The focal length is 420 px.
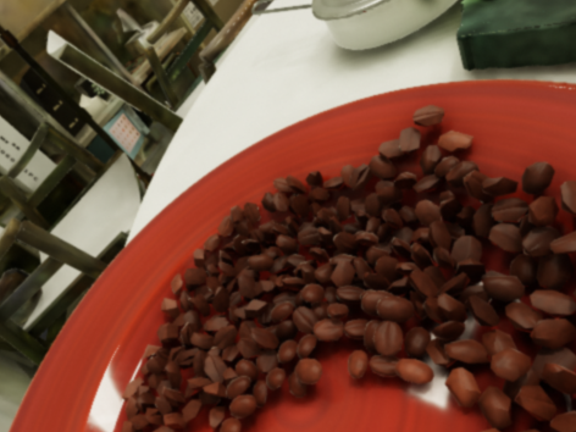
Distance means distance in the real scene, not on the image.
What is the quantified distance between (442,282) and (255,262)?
7.4 centimetres

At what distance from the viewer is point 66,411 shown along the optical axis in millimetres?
164

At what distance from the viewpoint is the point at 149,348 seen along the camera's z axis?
177mm

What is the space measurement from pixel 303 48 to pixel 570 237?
26.1 centimetres

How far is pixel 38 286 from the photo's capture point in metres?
0.847

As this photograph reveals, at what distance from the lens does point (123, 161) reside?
3.950ft

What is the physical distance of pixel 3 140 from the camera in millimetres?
1238

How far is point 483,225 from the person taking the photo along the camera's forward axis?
0.139 meters

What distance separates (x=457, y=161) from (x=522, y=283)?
0.048m

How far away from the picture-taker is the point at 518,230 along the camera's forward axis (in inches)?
5.18

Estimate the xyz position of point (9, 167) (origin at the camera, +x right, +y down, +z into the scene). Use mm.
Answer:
(-866, -145, 1253)

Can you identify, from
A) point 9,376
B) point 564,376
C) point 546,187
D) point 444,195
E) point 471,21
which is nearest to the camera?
point 564,376

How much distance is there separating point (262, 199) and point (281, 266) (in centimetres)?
3.8

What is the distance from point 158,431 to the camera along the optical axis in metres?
0.145

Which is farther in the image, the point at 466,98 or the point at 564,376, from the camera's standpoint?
the point at 466,98

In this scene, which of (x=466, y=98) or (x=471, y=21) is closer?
(x=466, y=98)

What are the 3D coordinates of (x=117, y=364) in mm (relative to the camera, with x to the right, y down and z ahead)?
(-77, 68, 178)

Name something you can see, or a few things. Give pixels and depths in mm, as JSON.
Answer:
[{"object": "brown beans", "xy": [365, 330], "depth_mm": 135}, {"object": "dark green block", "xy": [561, 14], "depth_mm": 179}]
